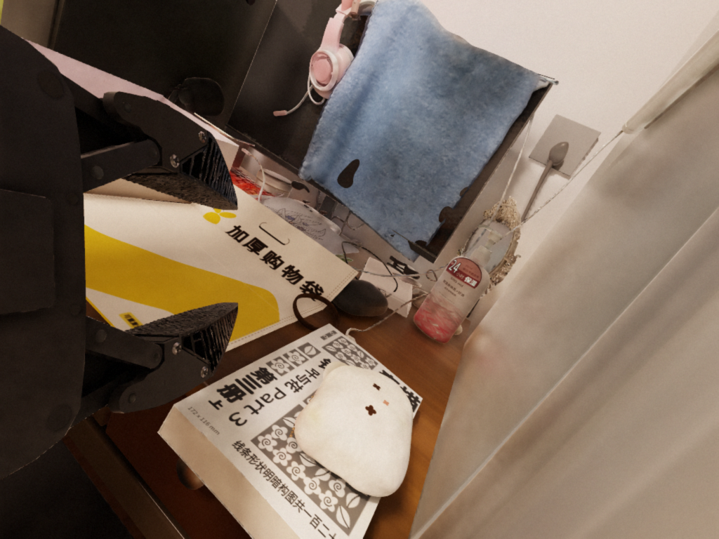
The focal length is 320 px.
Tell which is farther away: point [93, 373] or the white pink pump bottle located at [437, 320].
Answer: white pink pump bottle located at [437, 320]
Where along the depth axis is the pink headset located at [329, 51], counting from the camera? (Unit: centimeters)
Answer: 56.9
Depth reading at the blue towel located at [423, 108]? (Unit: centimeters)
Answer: 55.3
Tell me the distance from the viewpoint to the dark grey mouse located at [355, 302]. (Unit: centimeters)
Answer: 42.2
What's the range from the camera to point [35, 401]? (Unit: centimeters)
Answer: 6.0
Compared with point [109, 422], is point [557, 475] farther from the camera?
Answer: no
